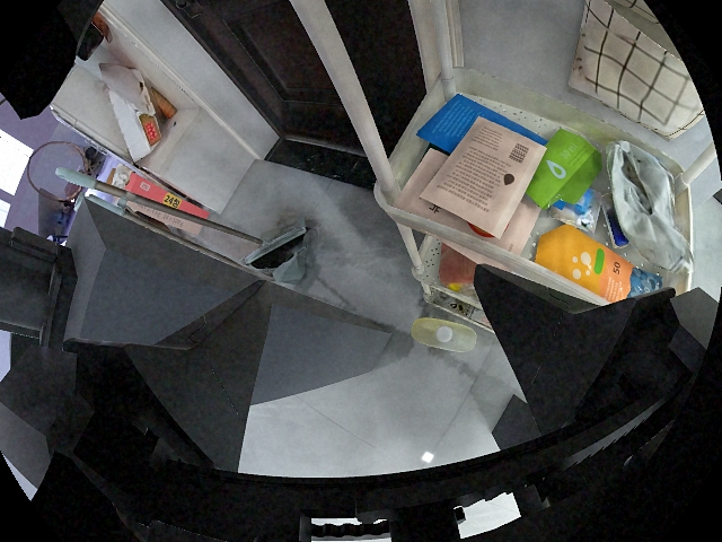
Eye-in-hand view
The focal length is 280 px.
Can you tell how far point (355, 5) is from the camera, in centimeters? approx. 39.8 centimeters
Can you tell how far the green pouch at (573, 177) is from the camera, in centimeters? approx. 22.2 centimeters
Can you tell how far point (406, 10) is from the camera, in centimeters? approx. 37.3 centimeters
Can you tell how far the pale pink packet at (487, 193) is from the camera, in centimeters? approx. 22.9 centimeters
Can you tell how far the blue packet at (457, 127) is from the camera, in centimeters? approx. 27.3 centimeters
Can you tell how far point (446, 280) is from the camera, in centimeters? approx. 53.0 centimeters
